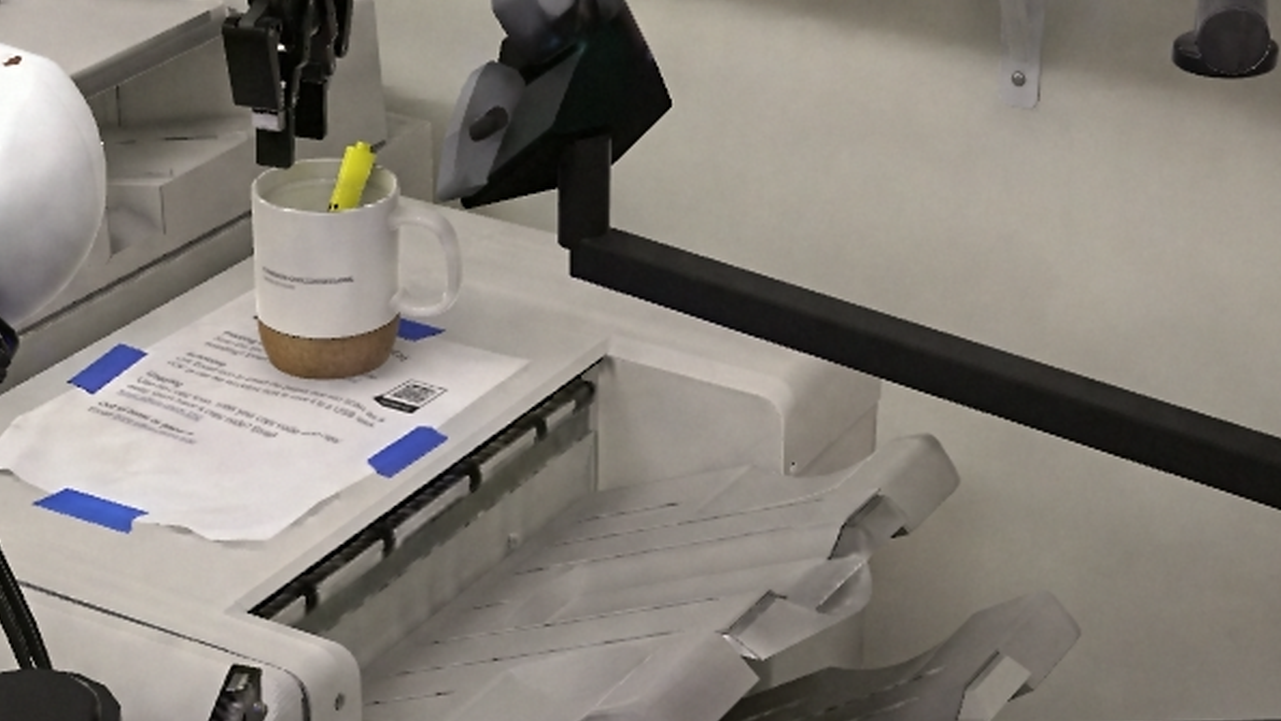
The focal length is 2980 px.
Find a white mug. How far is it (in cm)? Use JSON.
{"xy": [341, 310], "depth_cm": 179.1}
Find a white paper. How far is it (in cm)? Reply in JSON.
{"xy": [149, 470], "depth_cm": 169.9}
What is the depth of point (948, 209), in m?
2.11
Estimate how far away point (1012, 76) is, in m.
2.05
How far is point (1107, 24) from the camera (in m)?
2.01
